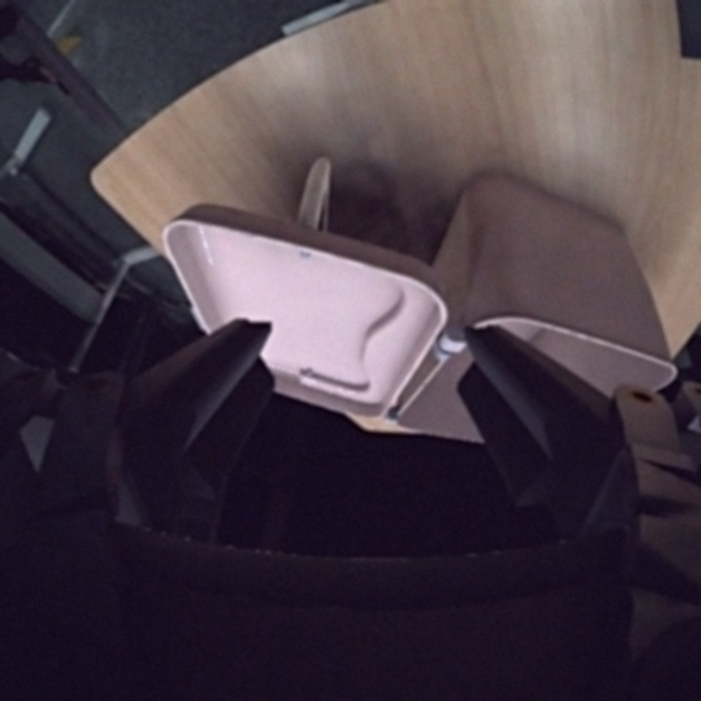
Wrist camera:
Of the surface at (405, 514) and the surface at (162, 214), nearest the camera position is the surface at (162, 214).
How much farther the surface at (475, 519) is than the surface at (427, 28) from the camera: 143 centimeters.
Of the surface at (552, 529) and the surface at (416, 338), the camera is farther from the surface at (552, 529).
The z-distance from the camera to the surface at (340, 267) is 18 centimeters.
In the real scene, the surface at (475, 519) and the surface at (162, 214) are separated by 181 centimeters, point to point.
